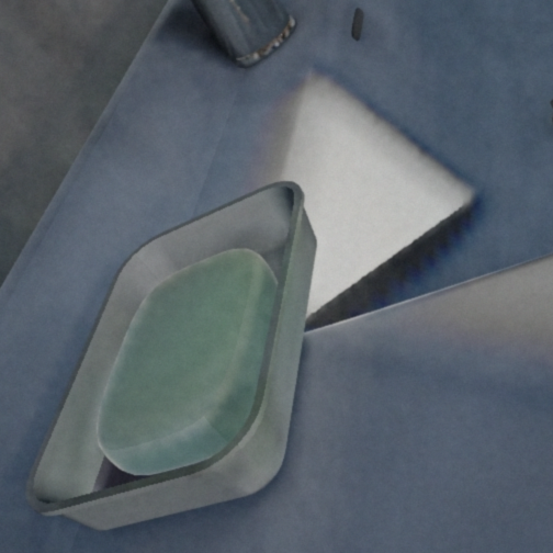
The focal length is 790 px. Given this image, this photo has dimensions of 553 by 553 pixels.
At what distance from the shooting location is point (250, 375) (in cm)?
23.3

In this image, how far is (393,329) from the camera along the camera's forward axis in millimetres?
239

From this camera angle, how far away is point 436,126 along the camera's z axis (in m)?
0.476

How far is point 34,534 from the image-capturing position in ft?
0.835

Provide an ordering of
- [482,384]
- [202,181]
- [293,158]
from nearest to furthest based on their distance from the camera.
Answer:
[482,384] → [293,158] → [202,181]

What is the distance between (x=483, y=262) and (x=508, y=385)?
0.712 ft

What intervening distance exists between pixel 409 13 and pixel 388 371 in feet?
1.305

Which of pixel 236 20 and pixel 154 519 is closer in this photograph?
pixel 154 519

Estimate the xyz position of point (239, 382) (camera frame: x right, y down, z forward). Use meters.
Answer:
(-0.011, 0.031, 0.229)

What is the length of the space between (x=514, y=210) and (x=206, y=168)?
0.177 metres

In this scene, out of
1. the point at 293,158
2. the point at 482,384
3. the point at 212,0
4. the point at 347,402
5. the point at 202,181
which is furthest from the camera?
the point at 212,0

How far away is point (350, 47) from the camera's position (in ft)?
1.541

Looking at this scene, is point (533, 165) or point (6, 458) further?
point (533, 165)

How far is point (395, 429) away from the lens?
0.689 ft

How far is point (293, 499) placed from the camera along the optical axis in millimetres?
213

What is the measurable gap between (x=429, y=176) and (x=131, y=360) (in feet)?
0.776

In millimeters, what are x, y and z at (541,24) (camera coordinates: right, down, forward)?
(200, -190, 602)

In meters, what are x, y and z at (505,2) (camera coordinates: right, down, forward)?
(0.185, -0.222, 0.647)

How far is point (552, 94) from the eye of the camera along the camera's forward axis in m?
0.534

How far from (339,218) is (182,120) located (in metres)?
0.123

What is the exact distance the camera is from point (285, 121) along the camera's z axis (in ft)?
1.304

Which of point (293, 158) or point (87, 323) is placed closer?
point (87, 323)

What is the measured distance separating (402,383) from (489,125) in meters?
0.337
